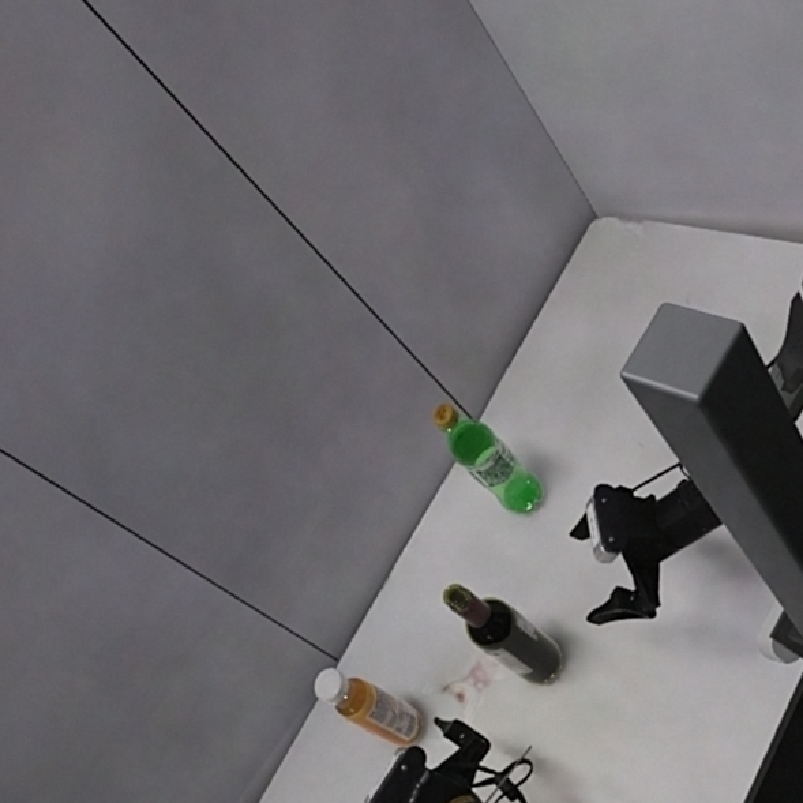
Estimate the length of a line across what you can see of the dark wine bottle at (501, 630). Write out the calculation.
Real size ≈ 6.1 cm
Endpoints: (485, 652), (517, 610)
Apparent size = √((517 - 485)² + (652 - 610)²) = 53 px
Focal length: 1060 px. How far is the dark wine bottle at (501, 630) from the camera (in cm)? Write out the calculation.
Depth = focal length · real size / apparent size = 1060 · 6.1 / 53 = 122.0 cm
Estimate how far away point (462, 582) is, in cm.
146.7
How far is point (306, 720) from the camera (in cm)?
148.3
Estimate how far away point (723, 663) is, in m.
1.222
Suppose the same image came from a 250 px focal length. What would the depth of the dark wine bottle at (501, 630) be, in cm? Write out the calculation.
Depth = focal length · real size / apparent size = 250 · 6.1 / 53 = 28.8 cm
